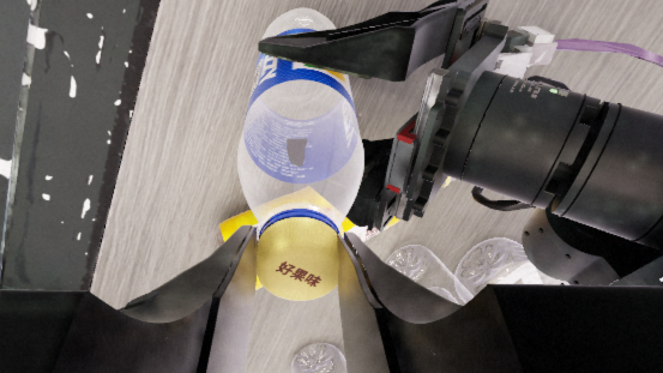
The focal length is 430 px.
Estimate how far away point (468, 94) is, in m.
0.206
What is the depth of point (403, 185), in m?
0.220
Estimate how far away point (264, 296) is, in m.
0.448
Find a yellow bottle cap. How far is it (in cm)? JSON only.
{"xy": [294, 247], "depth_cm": 13.7}
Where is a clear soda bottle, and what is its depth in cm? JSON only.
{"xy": [285, 104], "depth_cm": 17.8}
